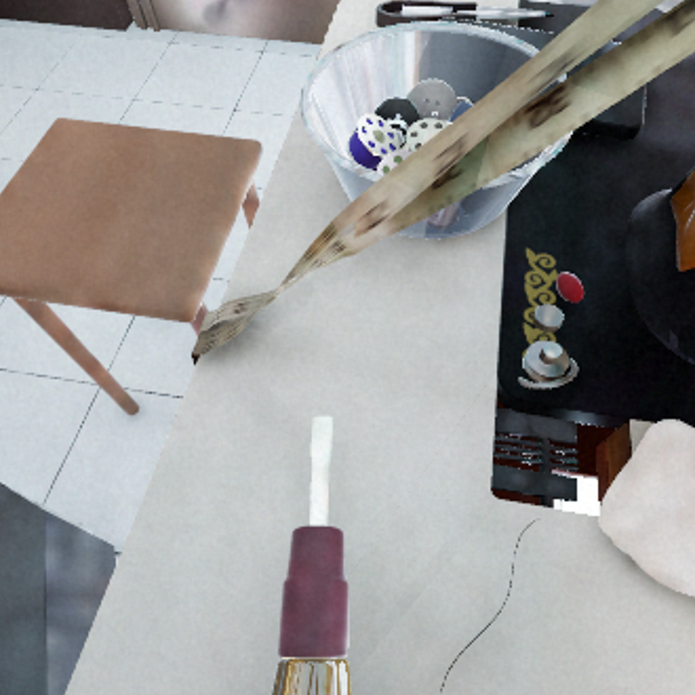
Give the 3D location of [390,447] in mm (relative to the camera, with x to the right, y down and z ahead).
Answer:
(14, 33, 161)

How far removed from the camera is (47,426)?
99.6 centimetres

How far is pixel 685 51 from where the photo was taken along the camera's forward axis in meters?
0.085

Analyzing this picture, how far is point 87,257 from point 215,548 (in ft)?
1.822

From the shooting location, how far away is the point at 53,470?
37.24 inches

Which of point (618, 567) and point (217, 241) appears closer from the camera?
point (618, 567)

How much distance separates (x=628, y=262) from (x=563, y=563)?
0.389 ft

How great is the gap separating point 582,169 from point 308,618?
22.0 centimetres

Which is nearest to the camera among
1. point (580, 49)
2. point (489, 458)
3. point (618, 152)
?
point (580, 49)

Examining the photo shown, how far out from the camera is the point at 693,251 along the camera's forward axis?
165 millimetres

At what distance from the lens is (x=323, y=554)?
8.3cm

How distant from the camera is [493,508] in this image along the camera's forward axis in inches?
5.87

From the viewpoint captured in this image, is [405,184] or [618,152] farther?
[618,152]

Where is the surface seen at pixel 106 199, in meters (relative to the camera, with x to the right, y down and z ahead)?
(-0.295, -0.176, 0.667)

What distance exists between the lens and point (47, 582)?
1.980 feet

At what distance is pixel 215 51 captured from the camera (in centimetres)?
170.0

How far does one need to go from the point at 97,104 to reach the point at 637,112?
1.668 meters
